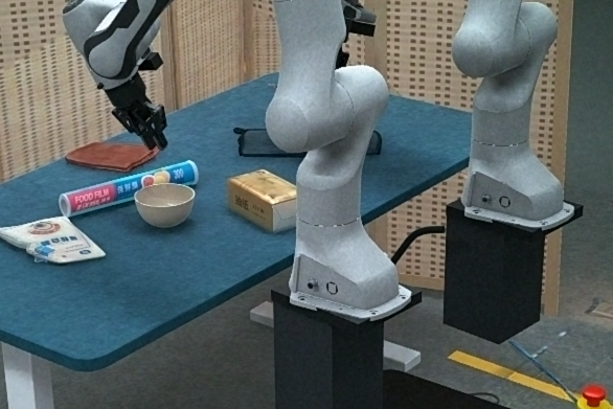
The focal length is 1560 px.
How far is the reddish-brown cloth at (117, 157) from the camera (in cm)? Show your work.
True size ≈ 18.8 cm
Edge pixels: (65, 155), (151, 159)
Size in pixels = √((151 − 65)² + (159 − 155)²) = 86 px
Depth = focal length × true size / size in pixels = 1560 × 18.8 / 86 = 341.0 cm
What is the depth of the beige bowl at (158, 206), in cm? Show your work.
True size ≈ 10.9 cm
Edge pixels: (135, 205), (192, 205)
Size in pixels = 192 − 135 = 57 px
Depth = focal length × true size / size in pixels = 1560 × 10.9 / 57 = 298.3 cm
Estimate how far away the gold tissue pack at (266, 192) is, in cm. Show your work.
True size ≈ 10.7 cm
Edge pixels: (252, 221), (275, 175)
Size in pixels = √((275 − 252)² + (221 − 175)²) = 51 px
Depth = focal length × true size / size in pixels = 1560 × 10.7 / 51 = 327.3 cm
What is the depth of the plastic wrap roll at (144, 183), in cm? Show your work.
True size ≈ 30.3 cm
Edge pixels: (59, 206), (197, 170)
Size in pixels = √((197 − 59)² + (206 − 170)²) = 143 px
Depth = focal length × true size / size in pixels = 1560 × 30.3 / 143 = 330.5 cm
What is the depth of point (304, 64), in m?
2.538
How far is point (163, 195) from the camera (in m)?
3.111
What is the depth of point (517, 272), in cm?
307.3
